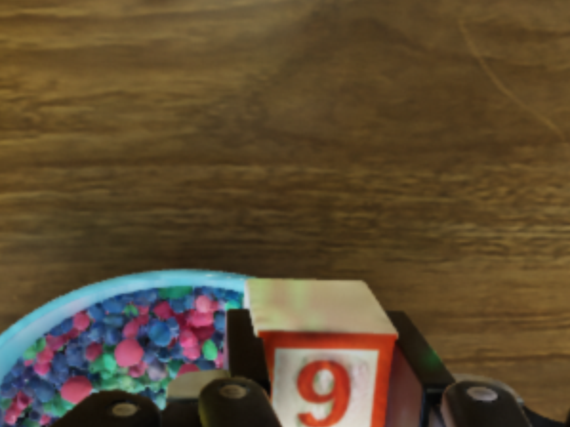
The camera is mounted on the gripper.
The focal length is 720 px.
From the viewpoint of this photo, the point at <96, 203> is 26.9 cm away.
The distance from the camera to the point at <241, 401> is 11.7 cm.
Out of the point at <277, 365> and the point at <374, 27>, the one further from the camera is the point at <374, 27>.
From the lens, the point at <389, 298> is about 29.5 cm away.
The range from the camera to the point at <447, 122> is 28.0 cm.
The scene depth at the point at <162, 355> is 24.2 cm.
The vector from the point at <96, 203> to the point at <447, 122> has a length of 13.4 cm.
